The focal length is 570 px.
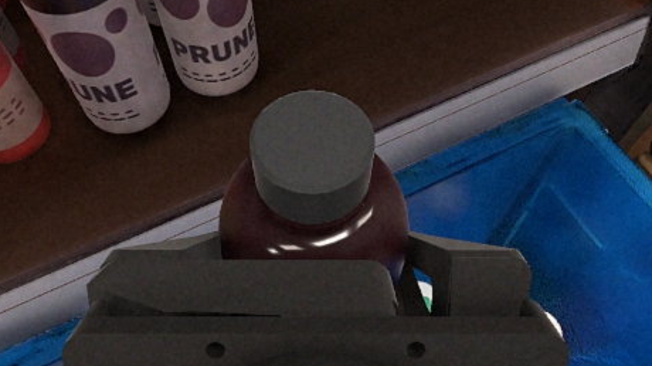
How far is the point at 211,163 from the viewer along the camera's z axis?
41.3 centimetres

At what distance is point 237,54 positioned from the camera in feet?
1.341

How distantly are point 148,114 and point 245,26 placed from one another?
9.4 centimetres

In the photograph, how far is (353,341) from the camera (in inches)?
4.44

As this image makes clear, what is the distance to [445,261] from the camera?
0.473 ft

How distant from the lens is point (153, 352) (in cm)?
11.3

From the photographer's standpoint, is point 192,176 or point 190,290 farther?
point 192,176

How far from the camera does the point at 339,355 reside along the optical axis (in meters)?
0.113

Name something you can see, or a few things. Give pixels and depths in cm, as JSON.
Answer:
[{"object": "prune juice bottle", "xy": [217, 39], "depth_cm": 38.7}]

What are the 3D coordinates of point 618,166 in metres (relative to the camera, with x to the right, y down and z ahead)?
(0.223, -0.012, 0.442)

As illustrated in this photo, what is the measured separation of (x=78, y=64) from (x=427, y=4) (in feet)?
0.953

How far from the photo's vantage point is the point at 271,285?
0.130 metres

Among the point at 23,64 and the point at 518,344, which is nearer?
the point at 518,344

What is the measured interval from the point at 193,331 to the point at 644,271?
44.2cm

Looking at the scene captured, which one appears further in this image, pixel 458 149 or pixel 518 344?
pixel 458 149

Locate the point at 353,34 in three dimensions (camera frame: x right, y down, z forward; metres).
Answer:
(0.023, -0.122, 0.479)

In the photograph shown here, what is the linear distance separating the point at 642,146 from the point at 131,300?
689mm

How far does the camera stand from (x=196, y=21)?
0.371m
